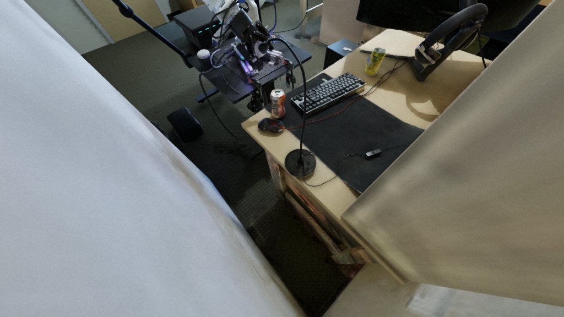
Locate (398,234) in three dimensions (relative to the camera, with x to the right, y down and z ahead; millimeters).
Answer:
(252, 164, 381)

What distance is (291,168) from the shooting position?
0.662 meters

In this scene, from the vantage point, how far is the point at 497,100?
147 mm

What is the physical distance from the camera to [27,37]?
0.355 metres

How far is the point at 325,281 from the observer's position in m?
1.134

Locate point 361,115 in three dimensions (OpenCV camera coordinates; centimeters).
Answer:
(35.6, -19.5, 79.4)

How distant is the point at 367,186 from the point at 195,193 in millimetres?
637

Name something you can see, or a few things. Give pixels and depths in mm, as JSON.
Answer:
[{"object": "black headphones", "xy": [426, 49], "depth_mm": 709}, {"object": "yellow can", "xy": [369, 69], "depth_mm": 900}, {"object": "black gooseneck desk lamp", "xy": [294, 165], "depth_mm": 667}, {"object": "black computer mouse", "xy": [262, 123], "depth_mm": 767}, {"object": "pink can", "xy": [278, 104], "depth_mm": 739}]

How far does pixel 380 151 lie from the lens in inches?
26.43

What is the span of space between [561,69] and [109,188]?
1.514ft

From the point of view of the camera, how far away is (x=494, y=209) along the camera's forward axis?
19.8 cm

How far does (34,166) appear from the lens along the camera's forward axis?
0.173 metres

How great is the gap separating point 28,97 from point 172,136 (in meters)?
1.794

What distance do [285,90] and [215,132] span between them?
938 mm

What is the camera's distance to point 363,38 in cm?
194.6

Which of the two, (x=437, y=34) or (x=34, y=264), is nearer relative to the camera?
(x=34, y=264)

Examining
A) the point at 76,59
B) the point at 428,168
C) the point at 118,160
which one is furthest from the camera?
the point at 76,59

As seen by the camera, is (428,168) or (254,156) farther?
(254,156)
